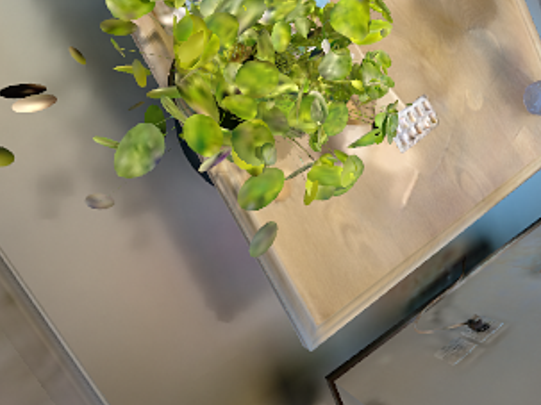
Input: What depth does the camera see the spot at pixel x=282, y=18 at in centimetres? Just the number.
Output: 54.7
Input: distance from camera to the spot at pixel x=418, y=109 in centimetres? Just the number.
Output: 83.6
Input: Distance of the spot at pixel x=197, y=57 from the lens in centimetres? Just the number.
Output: 45.7
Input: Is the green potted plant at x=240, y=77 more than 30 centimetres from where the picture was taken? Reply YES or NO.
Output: YES
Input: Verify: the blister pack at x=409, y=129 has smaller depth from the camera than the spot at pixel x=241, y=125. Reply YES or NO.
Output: NO
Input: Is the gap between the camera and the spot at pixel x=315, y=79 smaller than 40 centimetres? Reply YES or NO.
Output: NO
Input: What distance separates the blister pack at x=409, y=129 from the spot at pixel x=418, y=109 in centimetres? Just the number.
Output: 3.6
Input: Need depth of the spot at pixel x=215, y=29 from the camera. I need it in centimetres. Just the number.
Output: 51.1
